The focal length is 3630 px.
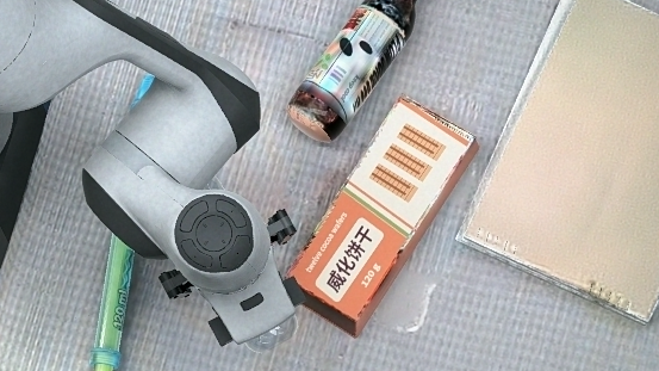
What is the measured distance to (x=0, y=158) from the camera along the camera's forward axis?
12.035 ft

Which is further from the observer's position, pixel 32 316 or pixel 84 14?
pixel 32 316

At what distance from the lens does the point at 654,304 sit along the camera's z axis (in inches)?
140.55

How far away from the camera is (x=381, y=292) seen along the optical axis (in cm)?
359.0

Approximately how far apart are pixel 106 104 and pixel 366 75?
0.887 feet

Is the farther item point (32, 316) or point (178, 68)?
point (32, 316)

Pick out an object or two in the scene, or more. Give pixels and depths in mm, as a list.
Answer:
- orange biscuit box [429, 161]: 3605 mm
- dark brown bottle [380, 41]: 3620 mm
- beige notebook [628, 141]: 3619 mm

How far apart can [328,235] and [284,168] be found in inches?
3.87

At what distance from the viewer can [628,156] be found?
3.615m

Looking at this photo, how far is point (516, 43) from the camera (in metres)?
3.672

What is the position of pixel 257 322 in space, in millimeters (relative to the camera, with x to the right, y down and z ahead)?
(-65, 125, 3312)

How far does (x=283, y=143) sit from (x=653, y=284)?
0.399 metres

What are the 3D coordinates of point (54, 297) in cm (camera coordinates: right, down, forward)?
(-27.5, 11.2, 362.0)

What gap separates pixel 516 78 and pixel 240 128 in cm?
51.4

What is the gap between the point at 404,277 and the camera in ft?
11.837

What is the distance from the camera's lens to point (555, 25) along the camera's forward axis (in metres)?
3.666

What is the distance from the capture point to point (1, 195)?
3700 mm

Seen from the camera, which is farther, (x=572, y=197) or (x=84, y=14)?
(x=572, y=197)
